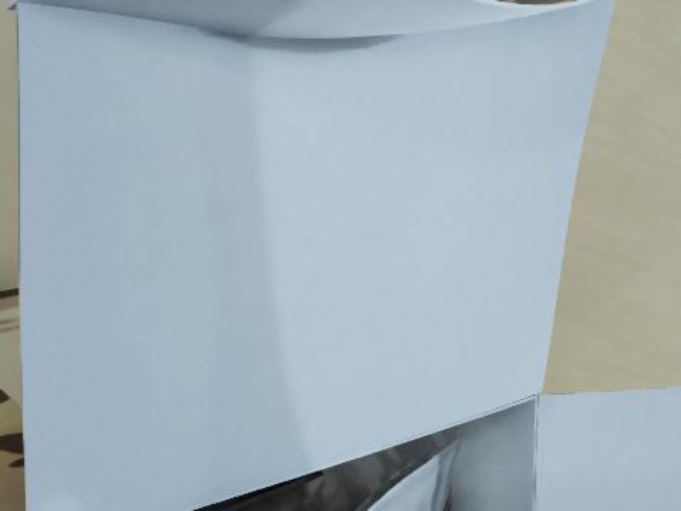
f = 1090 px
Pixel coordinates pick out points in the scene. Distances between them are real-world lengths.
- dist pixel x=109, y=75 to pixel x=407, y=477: 9 centimeters
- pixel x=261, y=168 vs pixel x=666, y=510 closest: pixel x=261, y=168
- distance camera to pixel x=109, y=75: 10 centimeters
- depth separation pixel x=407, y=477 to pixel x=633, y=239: 17 centimeters
